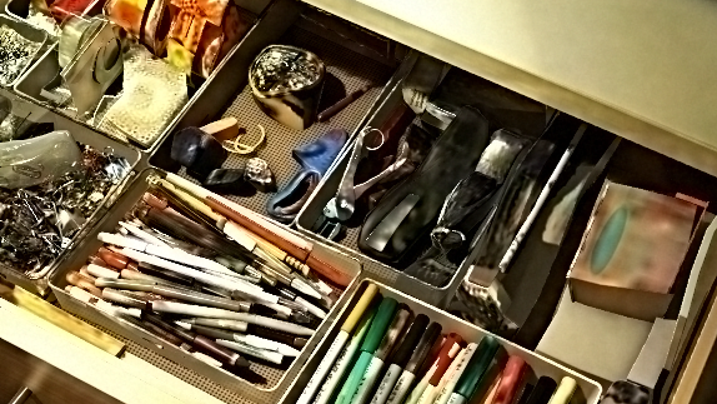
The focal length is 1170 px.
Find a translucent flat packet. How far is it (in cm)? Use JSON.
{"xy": [106, 49], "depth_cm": 112.3}
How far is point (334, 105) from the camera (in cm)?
115.6
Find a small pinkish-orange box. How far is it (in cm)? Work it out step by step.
Pixel: (635, 282)
Opposite edges: (609, 312), (655, 192)
Size in pixels = sqrt((655 - 609)^2 + (312 - 192)^2) = 129 px
True size: about 11.1 cm
Distance = focal length * true size / size in pixels = 1170 * 11.1 / 129 = 100.7 cm
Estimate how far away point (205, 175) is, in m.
1.099
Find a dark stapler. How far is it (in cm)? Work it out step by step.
Pixel: (422, 209)
Opposite edges: (368, 255), (487, 120)
Size in pixels = sqrt((487 - 368)^2 + (255 - 120)^2) = 180 px
True size: about 16.8 cm
Distance = focal length * true size / size in pixels = 1170 * 16.8 / 180 = 109.2 cm
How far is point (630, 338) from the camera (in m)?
1.006
